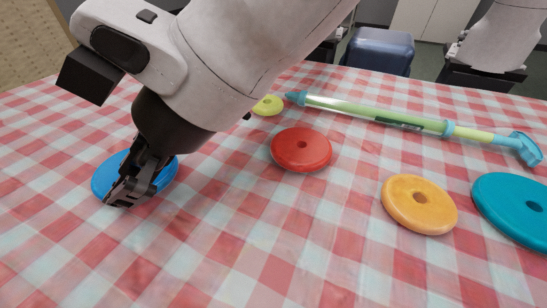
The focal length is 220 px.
Input: Please give distance of the orange disc at pixel (x=440, y=208) from the green toy water pump at pixel (x=361, y=110). I need it in m.
Output: 0.206
Input: How much further away from here is the green toy water pump at pixel (x=361, y=110) than the orange disc at pixel (x=440, y=208) in m?
Output: 0.141
Input: Estimate the real-world distance between the red disc at pixel (x=312, y=147) and the large teal disc at pixel (x=503, y=190). I need it in m.
Output: 0.253
Input: Estimate the camera's range to point (x=122, y=215). I need it in m.
Output: 0.266
